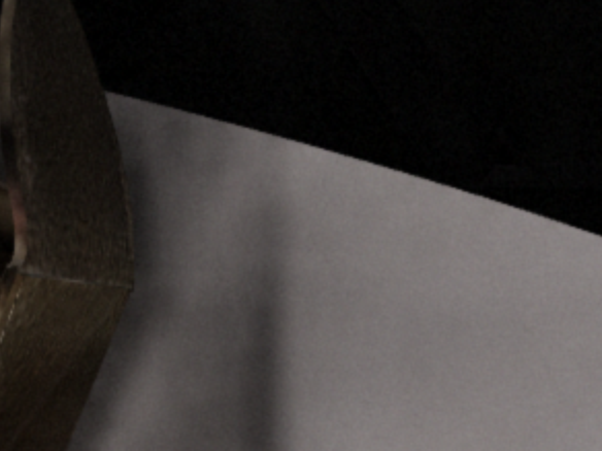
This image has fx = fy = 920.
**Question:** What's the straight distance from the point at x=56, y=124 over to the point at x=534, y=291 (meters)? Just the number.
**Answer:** 0.097

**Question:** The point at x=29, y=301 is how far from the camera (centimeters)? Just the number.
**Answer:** 9.5

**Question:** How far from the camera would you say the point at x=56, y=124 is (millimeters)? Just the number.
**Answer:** 107

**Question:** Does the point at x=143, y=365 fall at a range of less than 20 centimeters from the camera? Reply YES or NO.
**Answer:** YES

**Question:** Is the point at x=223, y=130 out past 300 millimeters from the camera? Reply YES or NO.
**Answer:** NO

